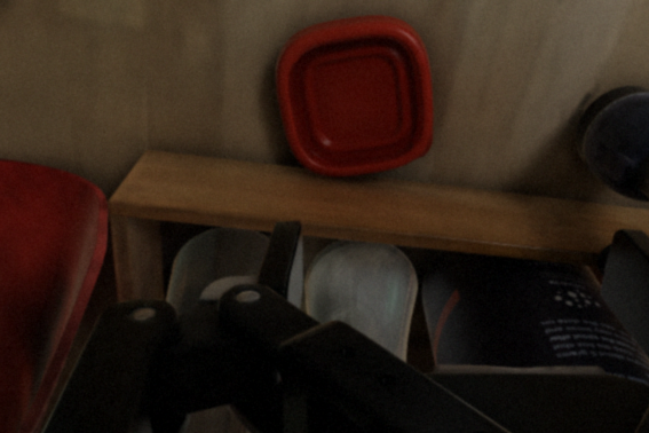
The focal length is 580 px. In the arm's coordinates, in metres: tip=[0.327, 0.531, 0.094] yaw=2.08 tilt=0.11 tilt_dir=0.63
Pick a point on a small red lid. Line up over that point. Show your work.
Small red lid: pixel (380, 104)
Going straight down, the gripper lands at: (411, 123)
Offset right in the picture ≈ -0.014 m
Offset up in the picture ≈ 0.007 m
Picture right, in the arm's axes = (cos(yaw), sin(yaw)) = (cos(2.08), sin(2.08)) = (-0.487, 0.873)
Picture up, in the arm's axes = (-sin(yaw), cos(yaw)) = (-0.873, -0.487)
Move = offset right × picture right + offset up × picture up = -0.014 × (-0.487, 0.873) + 0.007 × (-0.873, -0.487) = (0.001, -0.016) m
Goal = tip + move = (0.327, 0.531) + (0.001, -0.016) = (0.328, 0.515) m
Length of the move = √(0.001² + (-0.016)²) = 0.016 m
Lined up before moving (within 0.02 m)? 0.016 < 0.02, so yes
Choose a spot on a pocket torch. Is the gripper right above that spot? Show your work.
Pocket torch: pixel (639, 151)
Going straight down, the gripper lands at: (411, 123)
Offset right in the picture ≈ 0.087 m
Offset up in the picture ≈ 0.004 m
Picture right, in the arm's axes = (cos(yaw), sin(yaw)) = (cos(2.08), sin(2.08)) = (-0.487, 0.873)
Picture up, in the arm's axes = (-sin(yaw), cos(yaw)) = (-0.873, -0.487)
Move = offset right × picture right + offset up × picture up = 0.087 × (-0.487, 0.873) + 0.004 × (-0.873, -0.487) = (-0.046, 0.074) m
Goal = tip + move = (0.327, 0.531) + (-0.046, 0.074) = (0.281, 0.605) m
Length of the move = √((-0.046)² + 0.074²) = 0.087 m
Lined up (within 0.02 m)? 0.087 ≥ 0.02, so no
